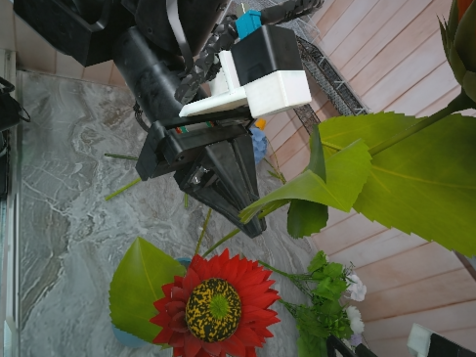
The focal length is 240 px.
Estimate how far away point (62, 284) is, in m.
0.405
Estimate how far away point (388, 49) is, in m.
0.669
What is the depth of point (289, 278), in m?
0.658
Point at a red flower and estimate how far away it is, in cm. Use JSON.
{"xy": [194, 312], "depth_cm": 17.8}
